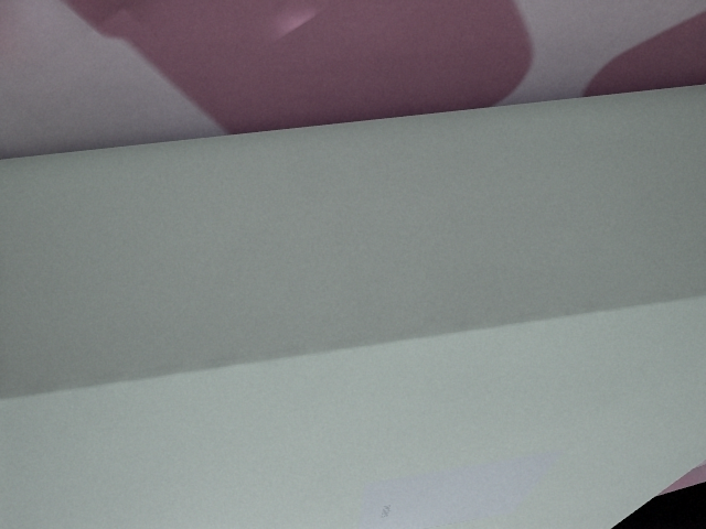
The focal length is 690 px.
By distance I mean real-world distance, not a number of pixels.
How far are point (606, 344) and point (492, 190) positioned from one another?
40mm

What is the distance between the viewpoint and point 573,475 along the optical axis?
22.9 centimetres

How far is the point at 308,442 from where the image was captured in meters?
0.159

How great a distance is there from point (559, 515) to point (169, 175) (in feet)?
0.712

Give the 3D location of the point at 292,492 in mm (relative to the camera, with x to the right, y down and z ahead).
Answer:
(-16, 62, 189)

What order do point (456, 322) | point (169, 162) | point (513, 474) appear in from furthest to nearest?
point (513, 474), point (169, 162), point (456, 322)

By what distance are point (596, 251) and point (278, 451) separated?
83 millimetres

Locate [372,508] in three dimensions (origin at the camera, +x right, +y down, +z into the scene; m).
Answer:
(0.006, 0.077, 0.218)

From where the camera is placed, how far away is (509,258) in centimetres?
13.6

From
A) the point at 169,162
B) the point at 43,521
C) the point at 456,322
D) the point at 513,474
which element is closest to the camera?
the point at 456,322

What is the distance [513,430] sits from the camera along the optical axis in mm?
179

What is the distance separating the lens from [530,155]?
5.97 inches

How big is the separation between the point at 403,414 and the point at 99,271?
72 mm

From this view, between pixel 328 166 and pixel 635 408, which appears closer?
pixel 328 166

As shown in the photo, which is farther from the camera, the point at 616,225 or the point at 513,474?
the point at 513,474

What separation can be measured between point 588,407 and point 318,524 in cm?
9.8

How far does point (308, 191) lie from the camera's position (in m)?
0.144

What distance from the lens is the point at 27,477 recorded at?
0.147 m

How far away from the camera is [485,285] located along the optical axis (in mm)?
132

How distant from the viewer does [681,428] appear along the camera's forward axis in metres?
0.205

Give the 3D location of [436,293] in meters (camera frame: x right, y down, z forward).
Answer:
(0.016, 0.006, 0.131)

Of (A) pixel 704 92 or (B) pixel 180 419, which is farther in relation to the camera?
(A) pixel 704 92

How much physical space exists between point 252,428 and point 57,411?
0.130 ft
